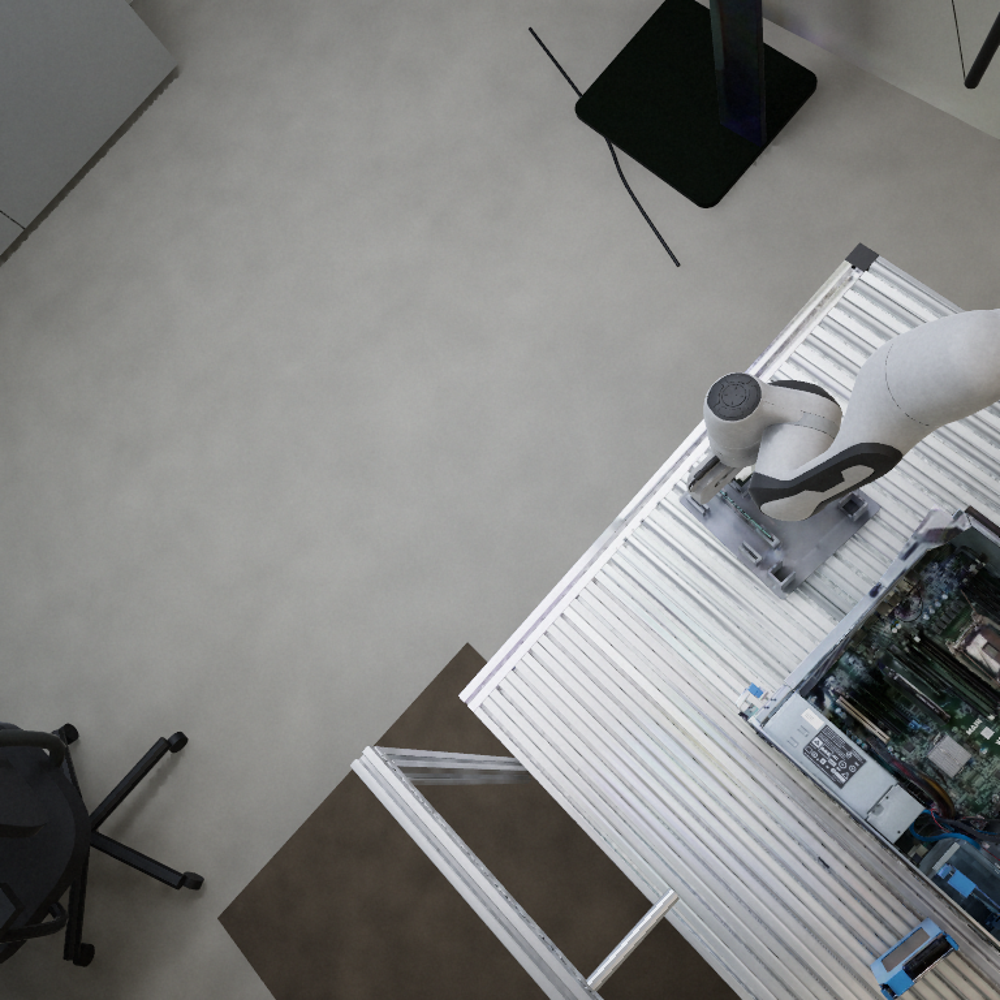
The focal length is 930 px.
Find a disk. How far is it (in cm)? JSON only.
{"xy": [909, 970], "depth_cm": 116.7}
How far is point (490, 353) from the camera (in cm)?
268.0
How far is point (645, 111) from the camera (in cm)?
273.0
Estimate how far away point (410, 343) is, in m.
2.77
